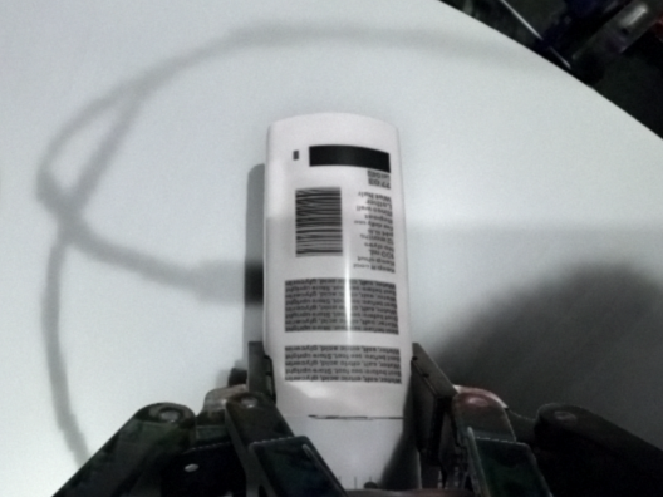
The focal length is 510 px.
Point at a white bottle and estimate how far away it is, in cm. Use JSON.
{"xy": [335, 291], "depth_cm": 15.0}
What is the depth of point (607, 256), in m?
0.189
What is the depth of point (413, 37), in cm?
20.8
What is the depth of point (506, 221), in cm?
19.1
